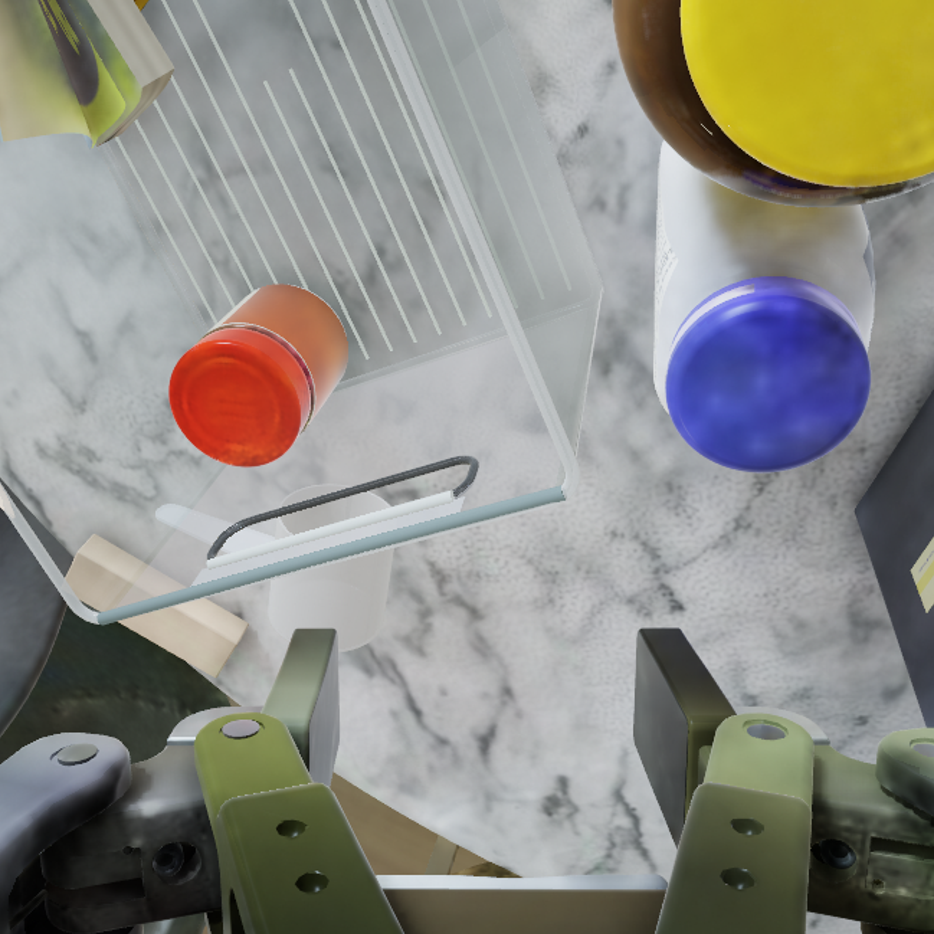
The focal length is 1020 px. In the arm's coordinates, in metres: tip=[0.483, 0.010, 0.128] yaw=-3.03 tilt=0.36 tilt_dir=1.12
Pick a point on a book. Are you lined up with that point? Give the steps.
Book: at (74, 3)
Going straight down, the gripper lands at: (582, 298)
Gap right in the picture ≈ -0.102 m
Gap up in the picture ≈ 0.098 m
Picture right, in the arm's axes = (cos(yaw), sin(yaw)) = (cos(-3.03), sin(-3.03)) = (-0.994, -0.111)
Picture up, in the arm's axes = (-sin(yaw), cos(yaw)) = (0.111, -0.994)
Move = gap right × picture right + gap up × picture up = -0.102 × (-0.994, -0.111) + 0.098 × (0.111, -0.994) = (0.112, -0.086) m
New position = tip + move = (0.483, 0.010) + (0.112, -0.086) = (0.595, -0.076) m
Distance to move = √(0.112² + (-0.086)²) = 0.141 m
Lined up (within 0.02 m)? 0.141 ≥ 0.02, so no
